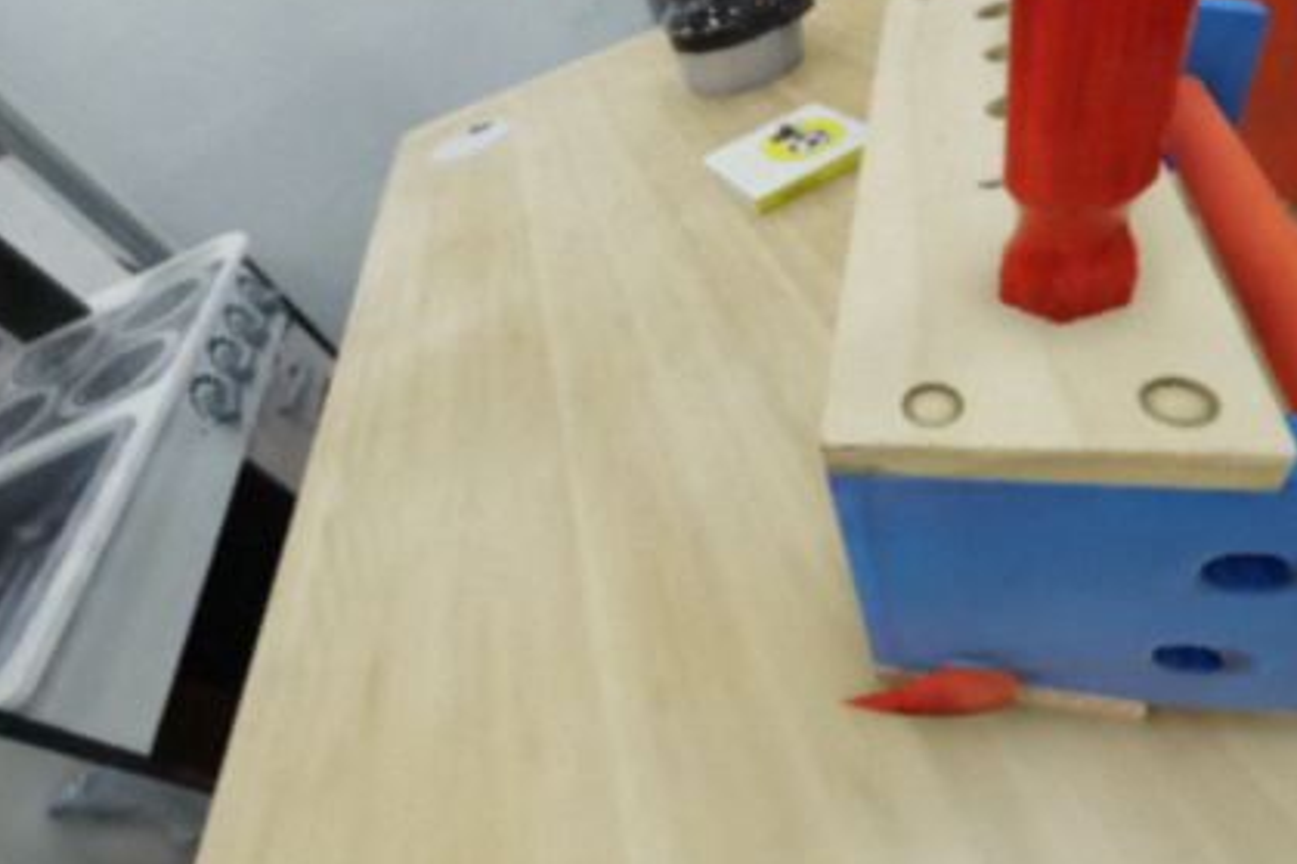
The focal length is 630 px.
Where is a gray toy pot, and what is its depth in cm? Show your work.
Location: (769, 35)
Opposite edges: (681, 75), (804, 30)
Apparent span = √((804 - 681)² + (75 - 30)²) = 131 px
Actual span ≈ 11.7 cm
Distance = focal length · actual span / apparent span = 630 · 11.7 / 131 = 56.3 cm
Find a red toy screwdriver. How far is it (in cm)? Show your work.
Location: (1100, 41)
Opposite edges: (1009, 10), (1187, 49)
Apparent span = √((1187 - 1009)² + (49 - 10)²) = 182 px
Actual span ≈ 2.4 cm
Distance = focal length · actual span / apparent span = 630 · 2.4 / 182 = 8.3 cm
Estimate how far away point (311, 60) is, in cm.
106.4
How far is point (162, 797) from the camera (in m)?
0.38
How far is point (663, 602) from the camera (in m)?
0.24
